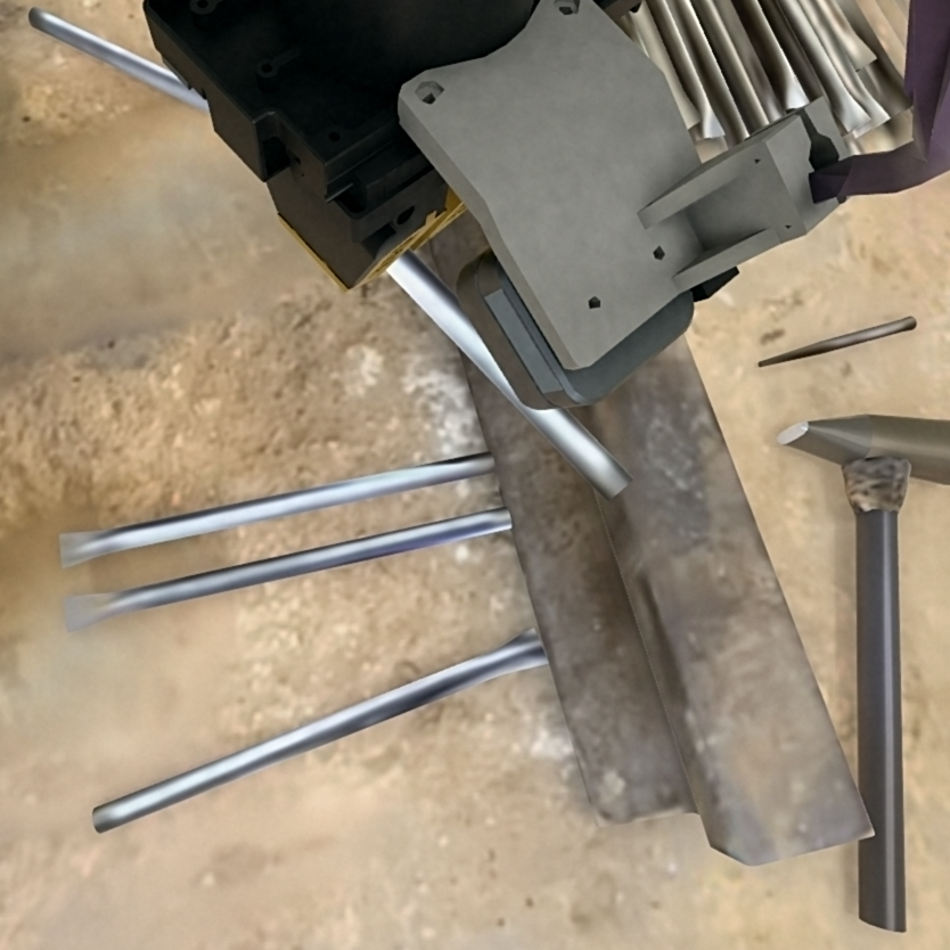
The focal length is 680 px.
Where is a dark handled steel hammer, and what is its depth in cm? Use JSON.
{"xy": [857, 448], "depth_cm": 32.3}
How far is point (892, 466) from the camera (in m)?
0.318
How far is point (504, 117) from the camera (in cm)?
13.9
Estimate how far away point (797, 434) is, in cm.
33.0
